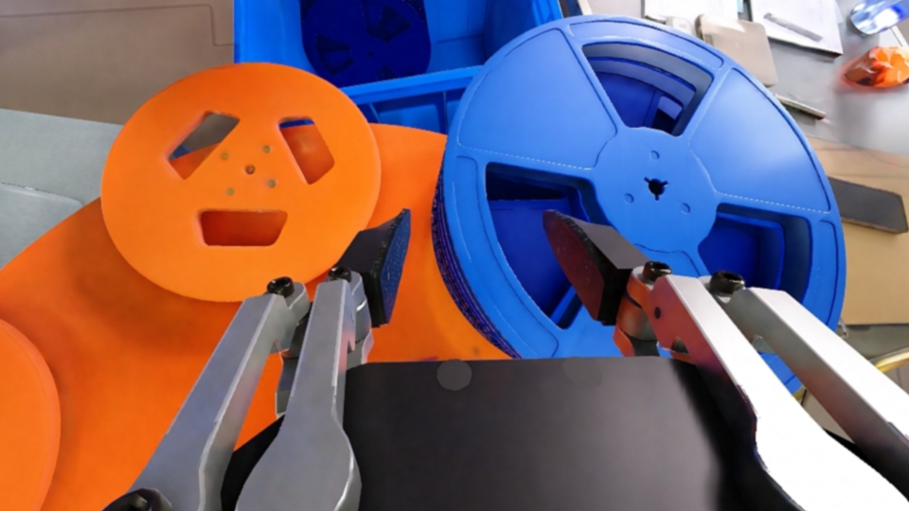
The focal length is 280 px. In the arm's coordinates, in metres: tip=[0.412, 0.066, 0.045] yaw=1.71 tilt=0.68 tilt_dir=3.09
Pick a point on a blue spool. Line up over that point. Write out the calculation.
Blue spool: at (746, 144)
Going straight down, the gripper lands at: (457, 236)
Error right in the picture ≈ 0.250 m
Error up in the picture ≈ 0.084 m
Picture right, in the arm's axes = (cos(yaw), sin(yaw)) = (cos(1.71), sin(1.71)) = (-0.139, 0.990)
Picture up, in the arm's axes = (-sin(yaw), cos(yaw)) = (-0.990, -0.139)
Move = error right × picture right + error up × picture up = 0.250 × (-0.139, 0.990) + 0.084 × (-0.990, -0.139) = (-0.118, 0.236) m
Goal = tip + move = (0.412, 0.066) + (-0.118, 0.236) = (0.294, 0.302) m
Distance to move = √((-0.118)² + 0.236²) = 0.264 m
Lined up before the move (within 0.02 m)? 0.264 ≥ 0.02, so no
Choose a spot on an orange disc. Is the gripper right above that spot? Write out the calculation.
Orange disc: at (320, 219)
Going straight down, the gripper lands at: (457, 236)
Error right in the picture ≈ -0.129 m
Error up in the picture ≈ 0.042 m
Picture right, in the arm's axes = (cos(yaw), sin(yaw)) = (cos(1.71), sin(1.71)) = (-0.139, 0.990)
Picture up, in the arm's axes = (-sin(yaw), cos(yaw)) = (-0.990, -0.139)
Move = error right × picture right + error up × picture up = -0.129 × (-0.139, 0.990) + 0.042 × (-0.990, -0.139) = (-0.024, -0.134) m
Goal = tip + move = (0.412, 0.066) + (-0.024, -0.134) = (0.388, -0.068) m
Distance to move = √((-0.024)² + (-0.134)²) = 0.136 m
Lined up (within 0.02 m)? 0.136 ≥ 0.02, so no
